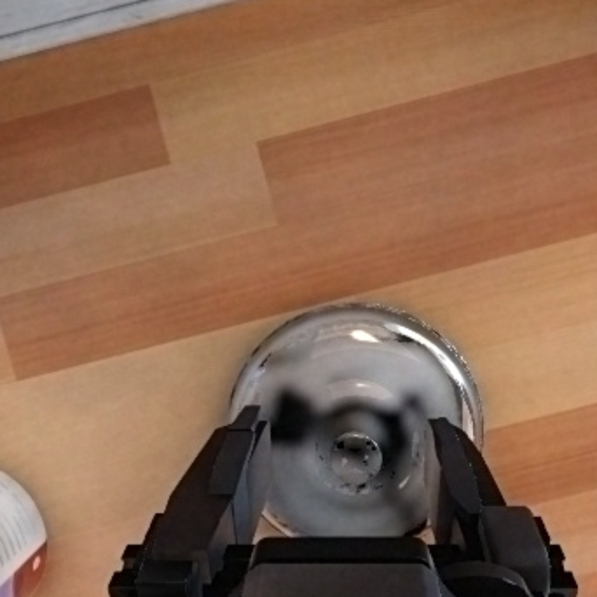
From where this photo was taken, how far away is point (42,547) (millimetres)?
194 millimetres

Range to point (542,391) (millimetres)?
170 millimetres

What is the distance between the camera and point (400,358) (millimetres)?
163 millimetres

i need the depth for point (384,351)
In millimetres, please.
163 millimetres

camera to point (589,349) distance pls
In millimetres, please.
166 millimetres

Looking at this photo, what's the depth of point (529,330) (millimetres)?
167 millimetres

Looking at this photo, what's the depth of point (140,182) (millimetres)?
174 millimetres

